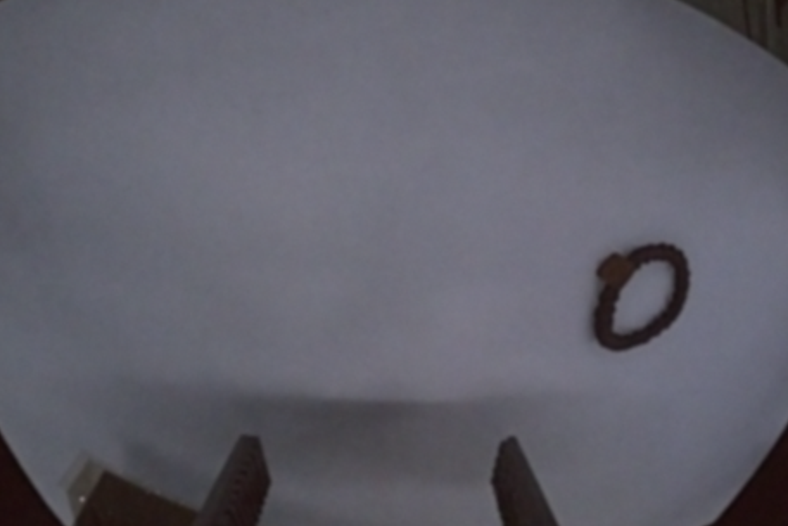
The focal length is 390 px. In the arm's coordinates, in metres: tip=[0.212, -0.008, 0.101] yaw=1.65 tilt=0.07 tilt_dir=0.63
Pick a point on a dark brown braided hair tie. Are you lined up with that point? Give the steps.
Dark brown braided hair tie: at (619, 269)
Going straight down, the gripper lands at: (375, 368)
Error right in the picture ≈ 0.110 m
Error up in the picture ≈ 0.049 m
Picture right, in the arm's axes = (cos(yaw), sin(yaw)) = (cos(1.65), sin(1.65)) = (-0.079, 0.997)
Picture up, in the arm's axes = (-sin(yaw), cos(yaw)) = (-0.997, -0.079)
Move = error right * picture right + error up * picture up = 0.110 * (-0.079, 0.997) + 0.049 * (-0.997, -0.079) = (-0.058, 0.106) m
Target = tip + move = (0.212, -0.008) + (-0.058, 0.106) = (0.154, 0.098) m
Length of the move = sqrt((-0.058)^2 + 0.106^2) = 0.121 m
Lined up (within 0.02 m)? 0.121 >= 0.02, so no
